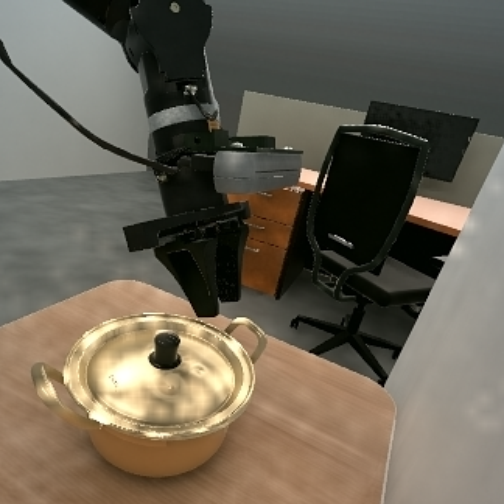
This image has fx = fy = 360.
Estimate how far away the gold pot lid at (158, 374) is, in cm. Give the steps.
Real span ≈ 16.2 cm
Edges: (63, 374), (255, 374)
Apparent span = 255 - 63 = 192 px
Depth = focal length × real span / apparent span = 360 × 16.2 / 192 = 30.4 cm
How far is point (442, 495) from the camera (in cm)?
20.3
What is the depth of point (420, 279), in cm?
167.1
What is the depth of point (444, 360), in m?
0.317
